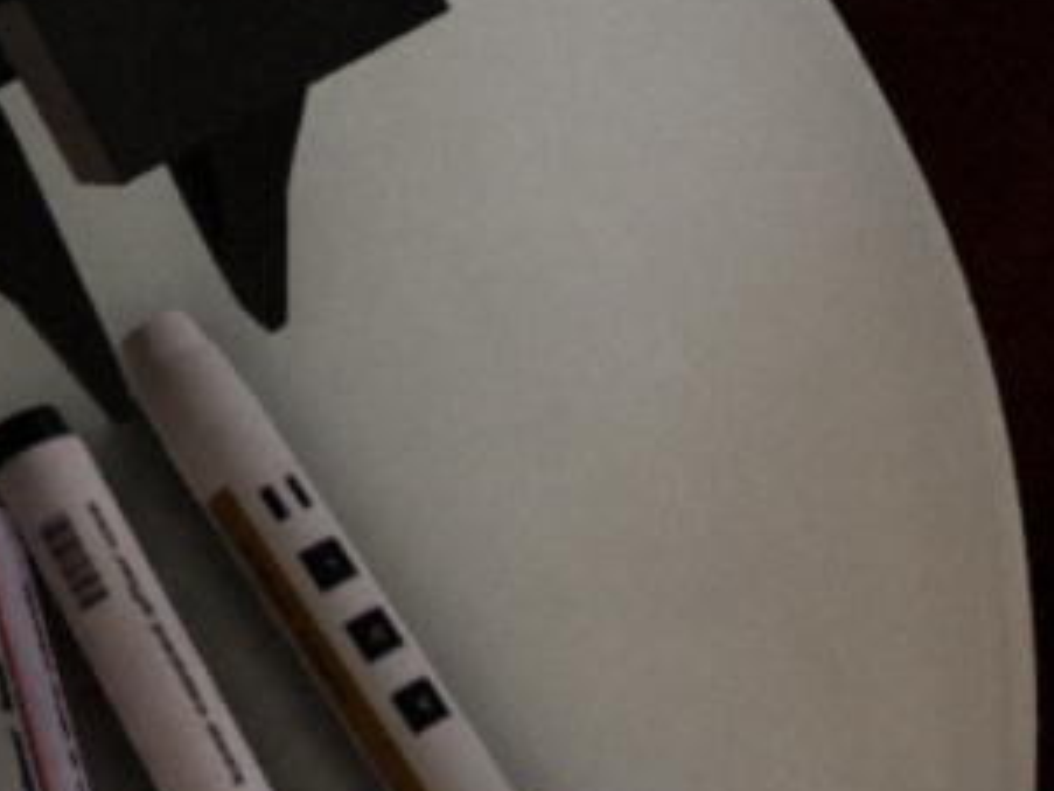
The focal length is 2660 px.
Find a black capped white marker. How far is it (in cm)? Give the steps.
Location: (99, 568)
Edges: (119, 719), (206, 673)
Apparent size = √((206 − 119)² + (719 − 673)²) = 98 px
Actual size ≈ 1.6 cm
Distance = focal length × actual size / apparent size = 2660 × 1.6 / 98 = 43.4 cm
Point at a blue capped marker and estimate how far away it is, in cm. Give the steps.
Location: (274, 554)
Edges: (266, 608), (356, 549)
Apparent size = √((356 − 266)² + (608 − 549)²) = 108 px
Actual size ≈ 1.8 cm
Distance = focal length × actual size / apparent size = 2660 × 1.8 / 108 = 44.3 cm
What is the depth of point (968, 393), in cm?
48.7
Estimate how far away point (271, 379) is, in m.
0.46
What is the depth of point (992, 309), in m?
1.46
